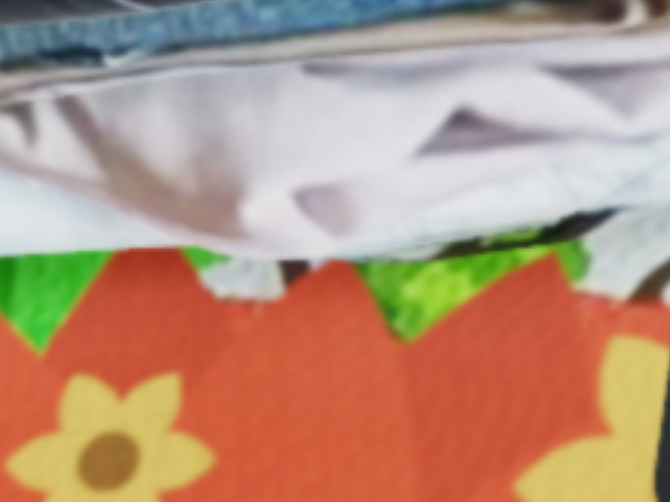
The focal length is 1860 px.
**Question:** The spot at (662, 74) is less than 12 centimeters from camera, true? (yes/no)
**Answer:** no

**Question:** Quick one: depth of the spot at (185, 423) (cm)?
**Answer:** The spot at (185, 423) sits about 30 centimeters away.

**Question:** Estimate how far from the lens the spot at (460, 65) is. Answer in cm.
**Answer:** Maybe 27 centimeters.

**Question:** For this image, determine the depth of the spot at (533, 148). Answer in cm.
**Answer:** Roughly 27 centimeters from the viewpoint.

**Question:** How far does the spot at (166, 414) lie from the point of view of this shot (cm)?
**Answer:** That's 30 centimeters.

